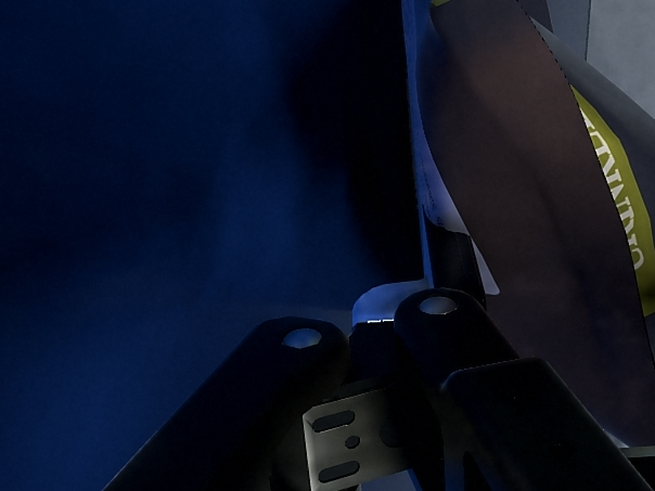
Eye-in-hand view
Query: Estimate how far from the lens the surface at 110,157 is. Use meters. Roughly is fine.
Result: 0.14
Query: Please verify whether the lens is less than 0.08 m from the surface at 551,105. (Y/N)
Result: N.
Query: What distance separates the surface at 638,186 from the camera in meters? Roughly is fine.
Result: 0.14
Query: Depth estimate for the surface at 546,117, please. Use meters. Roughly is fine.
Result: 0.12
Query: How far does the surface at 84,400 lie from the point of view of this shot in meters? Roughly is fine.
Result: 0.14
